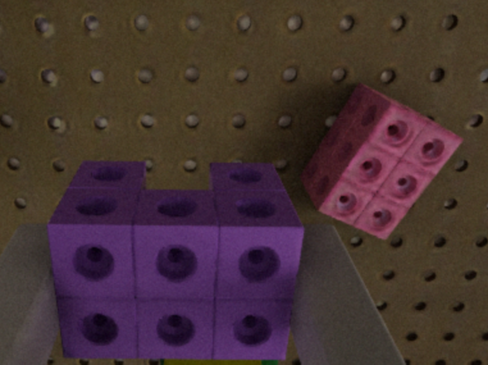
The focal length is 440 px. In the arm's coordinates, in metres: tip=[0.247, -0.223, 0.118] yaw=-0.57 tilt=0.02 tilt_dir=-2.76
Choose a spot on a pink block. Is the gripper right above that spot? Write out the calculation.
Pink block: at (381, 131)
Where the gripper would land: (182, 124)
Gap right in the picture: about 0.090 m
Gap up in the picture: about 0.010 m
Picture right, in the arm's axes = (cos(yaw), sin(yaw)) = (cos(-0.57), sin(-0.57)) = (0.842, -0.540)
Picture up, in the arm's axes = (-sin(yaw), cos(yaw)) = (0.540, 0.842)
Move = gap right * picture right + gap up * picture up = 0.090 * (0.842, -0.540) + 0.010 * (0.540, 0.842) = (0.081, -0.040) m
Target = tip + move = (0.247, -0.223) + (0.081, -0.040) = (0.328, -0.263) m
Length of the move = sqrt(0.081^2 + (-0.040)^2) = 0.090 m
Lined up (within 0.02 m)? 0.090 >= 0.02, so no
